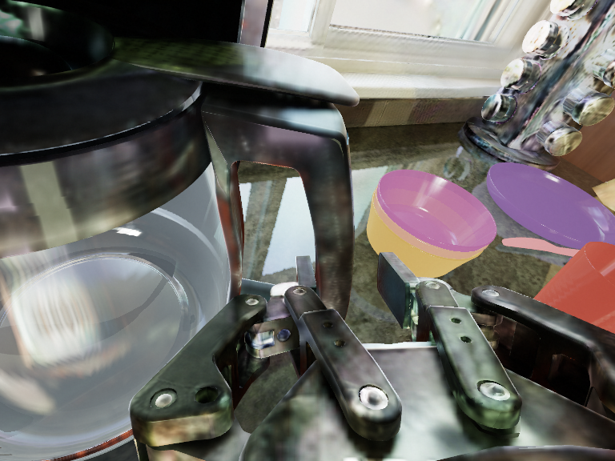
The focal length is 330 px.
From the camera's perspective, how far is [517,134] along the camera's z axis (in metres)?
0.611

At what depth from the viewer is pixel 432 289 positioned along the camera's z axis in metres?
0.125

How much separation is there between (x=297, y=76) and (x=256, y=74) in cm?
1.5

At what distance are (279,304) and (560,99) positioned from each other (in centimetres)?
65.1

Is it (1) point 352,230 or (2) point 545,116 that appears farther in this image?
(2) point 545,116

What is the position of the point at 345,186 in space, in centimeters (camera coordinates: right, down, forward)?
(1.3, -1.6, 11.6)

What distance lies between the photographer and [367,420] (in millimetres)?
66

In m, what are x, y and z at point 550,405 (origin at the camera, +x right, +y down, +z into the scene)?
(0.053, 0.039, 0.078)

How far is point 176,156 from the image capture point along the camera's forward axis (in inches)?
3.31

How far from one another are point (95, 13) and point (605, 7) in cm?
65.9

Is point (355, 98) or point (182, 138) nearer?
point (182, 138)

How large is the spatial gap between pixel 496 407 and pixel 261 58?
0.117 metres

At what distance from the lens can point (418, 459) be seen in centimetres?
6.5

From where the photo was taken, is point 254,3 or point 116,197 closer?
point 116,197

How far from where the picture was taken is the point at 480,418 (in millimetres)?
71

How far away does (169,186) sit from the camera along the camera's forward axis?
0.277 ft

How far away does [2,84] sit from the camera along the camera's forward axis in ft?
0.215
